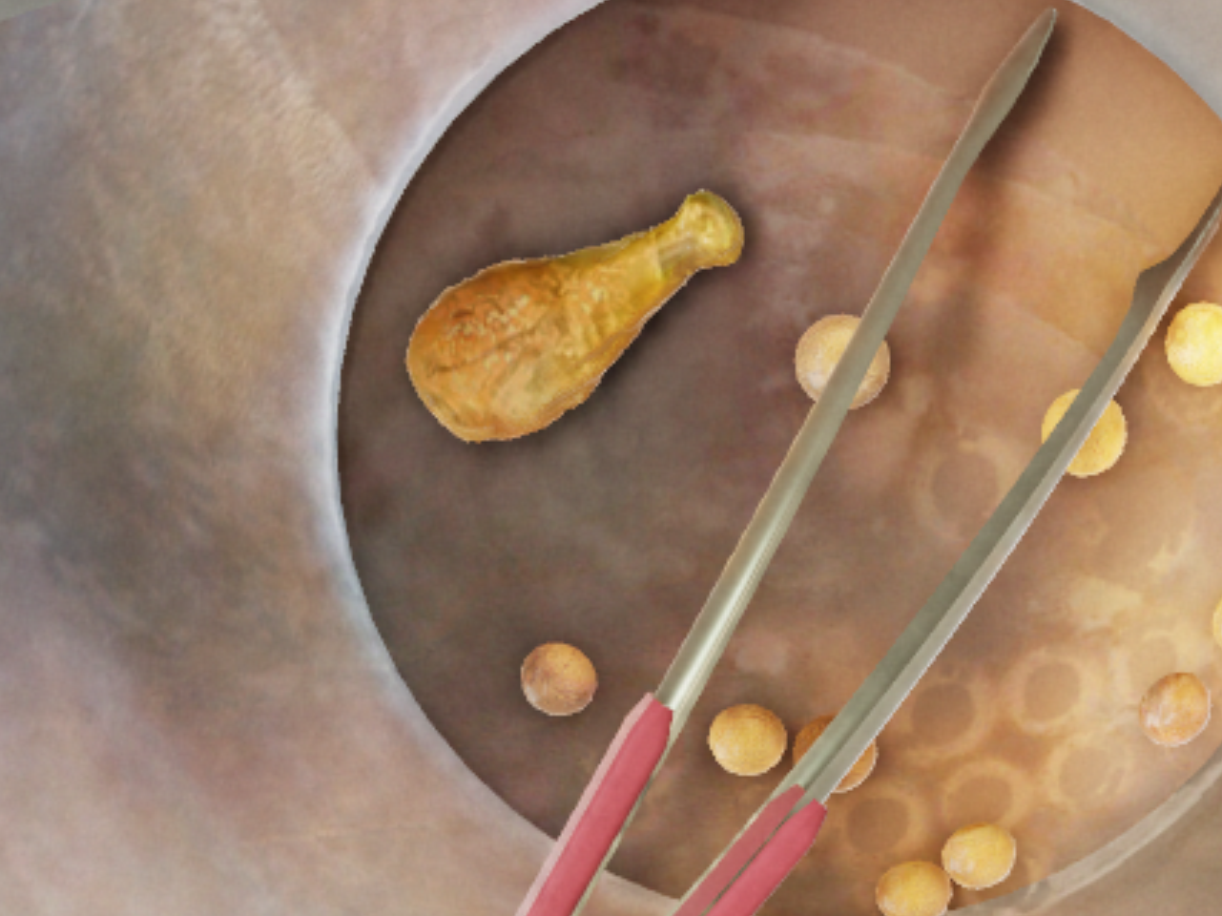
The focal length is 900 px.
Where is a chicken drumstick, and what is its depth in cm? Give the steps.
Position in the image: (522, 379)
Edges: (420, 398), (740, 226)
Size in the image = sqrt((740 - 420)^2 + (398 - 226)^2) = 363 px
Real size: about 10.3 cm
Distance from the camera = focal length * real size / size in the image = 900 * 10.3 / 363 = 25.5 cm
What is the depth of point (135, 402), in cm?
18.0
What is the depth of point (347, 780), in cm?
24.9
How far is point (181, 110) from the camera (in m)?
0.150
